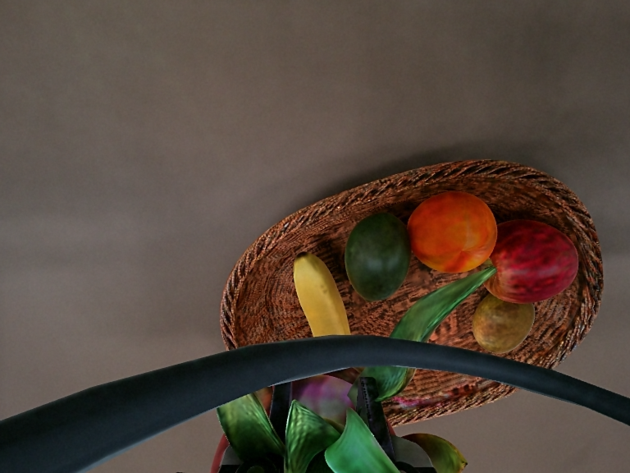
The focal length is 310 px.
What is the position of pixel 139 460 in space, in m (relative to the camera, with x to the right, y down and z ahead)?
(-0.245, 0.311, 0.426)

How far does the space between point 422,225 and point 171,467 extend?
47.6cm

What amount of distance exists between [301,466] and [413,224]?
0.209 meters

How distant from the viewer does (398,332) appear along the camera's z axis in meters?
0.122

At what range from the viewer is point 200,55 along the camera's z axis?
0.285 m

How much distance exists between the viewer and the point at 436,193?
0.947 feet

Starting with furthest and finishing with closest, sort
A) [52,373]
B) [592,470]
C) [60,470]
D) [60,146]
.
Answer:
[592,470], [52,373], [60,146], [60,470]

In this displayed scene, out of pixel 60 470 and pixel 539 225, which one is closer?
pixel 60 470

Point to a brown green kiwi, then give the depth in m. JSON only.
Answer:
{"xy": [494, 323], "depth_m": 0.289}

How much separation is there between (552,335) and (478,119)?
0.726 feet

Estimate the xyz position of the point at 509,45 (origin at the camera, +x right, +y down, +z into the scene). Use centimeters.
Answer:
(17.7, -17.4, 27.9)

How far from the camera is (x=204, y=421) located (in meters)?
0.405

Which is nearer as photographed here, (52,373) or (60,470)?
(60,470)

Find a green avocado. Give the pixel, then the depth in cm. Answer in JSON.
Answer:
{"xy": [376, 265], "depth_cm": 25.4}

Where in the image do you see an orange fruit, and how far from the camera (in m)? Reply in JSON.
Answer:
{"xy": [435, 237], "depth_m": 0.240}

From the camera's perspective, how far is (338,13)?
0.274 metres

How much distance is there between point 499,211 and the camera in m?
0.303

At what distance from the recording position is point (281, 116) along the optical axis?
29.9 centimetres

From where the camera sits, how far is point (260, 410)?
74 mm

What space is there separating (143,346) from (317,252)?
24.9 centimetres

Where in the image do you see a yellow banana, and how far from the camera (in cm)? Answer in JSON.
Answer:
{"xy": [329, 306], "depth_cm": 28.3}
